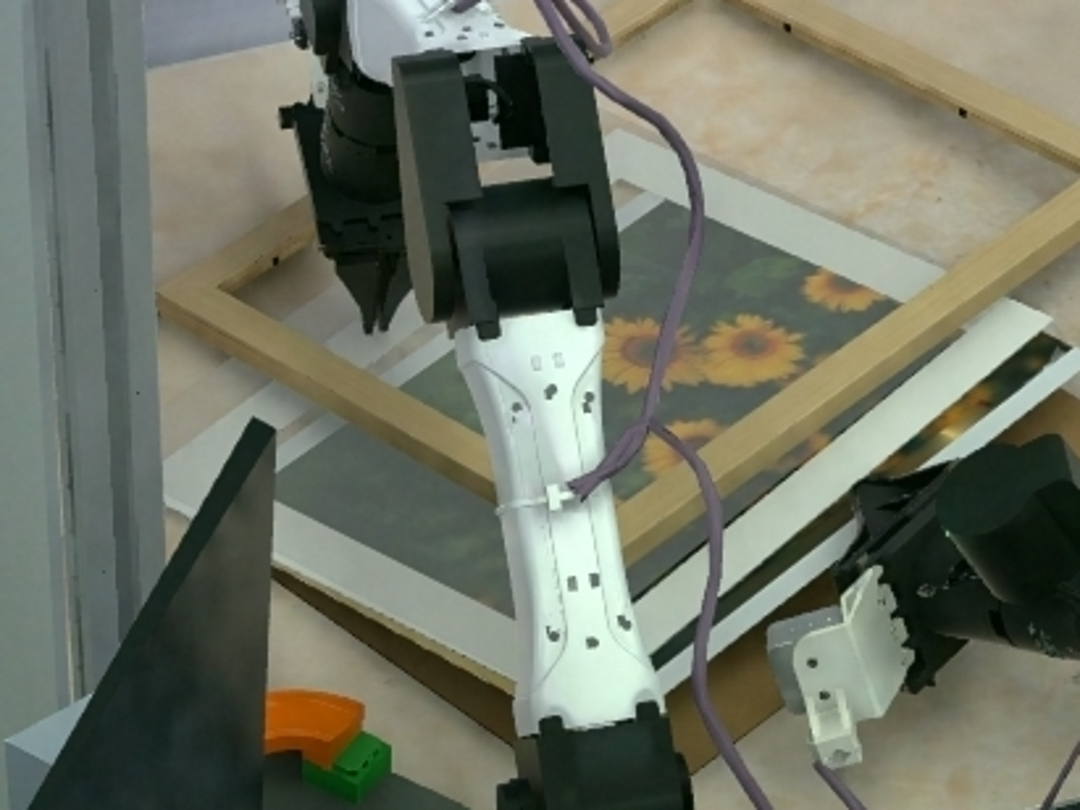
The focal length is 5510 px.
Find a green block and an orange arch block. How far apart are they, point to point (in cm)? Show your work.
Green block: pixel (353, 777), depth ~ 271.6 cm
Orange arch block: pixel (316, 716), depth ~ 272.3 cm
Gap across the image ~ 3.5 cm
Depth gap = 272.3 - 271.6 = 0.7 cm
Straight-line distance = sqrt(gap across the image**2 + depth gap**2) = sqrt(3.5**2 + 0.7**2) = 3.6 cm
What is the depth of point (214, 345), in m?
2.979
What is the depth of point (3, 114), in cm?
188.2
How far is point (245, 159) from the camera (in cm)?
310.6
